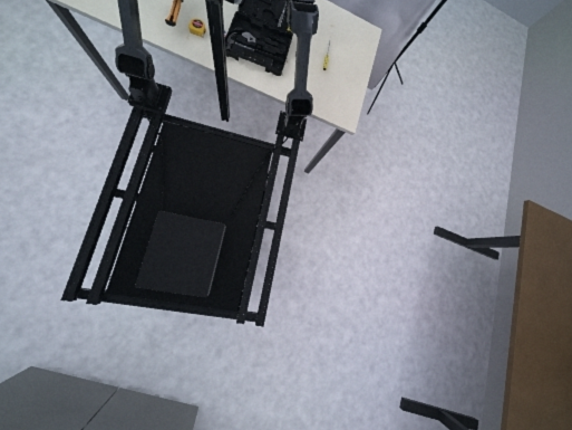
Input: At what distance from the camera does point (359, 162) appear?
Output: 1.95 meters
Input: Which sits further from the lens, point (571, 223) or the black toolbox at pixel (265, 12)?
Output: point (571, 223)
Input: Which is closest to the camera between point (258, 54) and point (369, 104)?
Output: point (258, 54)
Input: By what amount is point (194, 94) deeper than point (317, 104)?
Output: 0.67 meters
